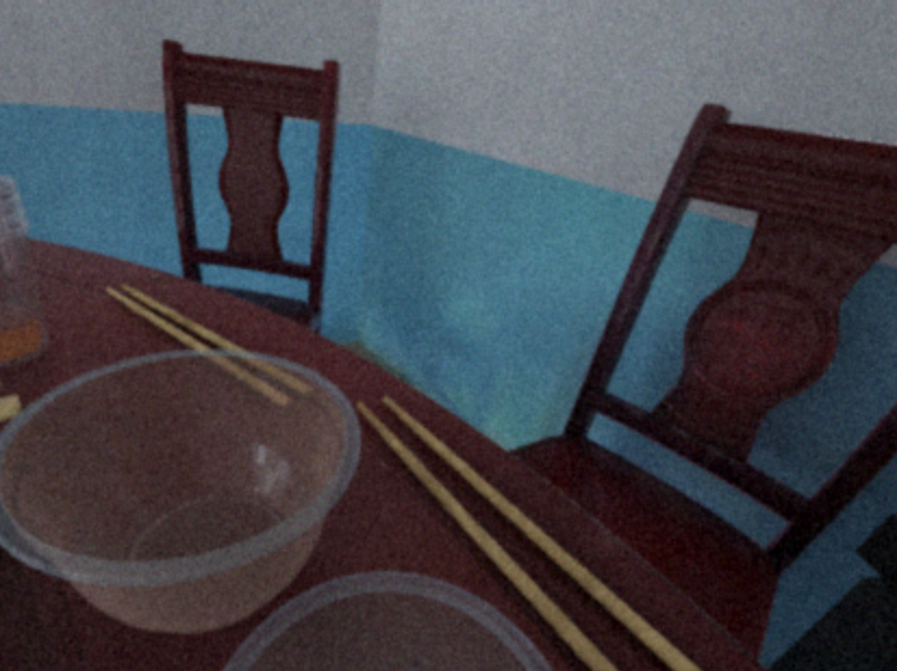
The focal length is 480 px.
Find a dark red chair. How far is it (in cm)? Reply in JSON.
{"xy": [231, 81], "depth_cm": 106.8}
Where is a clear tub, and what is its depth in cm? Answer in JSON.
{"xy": [161, 546], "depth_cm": 20.1}
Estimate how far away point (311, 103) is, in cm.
105.1
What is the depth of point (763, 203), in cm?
63.2
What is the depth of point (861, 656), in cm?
23.4
